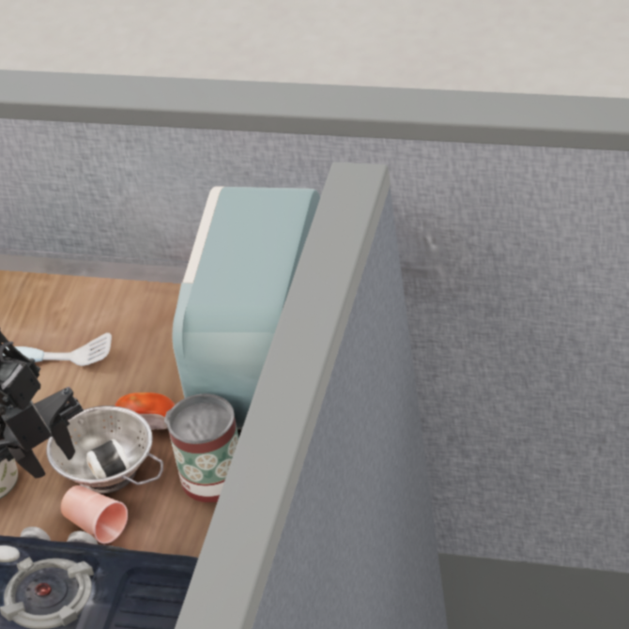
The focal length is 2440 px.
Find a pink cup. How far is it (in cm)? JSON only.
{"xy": [85, 505], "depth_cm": 220.8}
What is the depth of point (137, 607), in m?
2.103
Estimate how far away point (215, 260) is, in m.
2.239
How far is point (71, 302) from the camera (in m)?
2.459
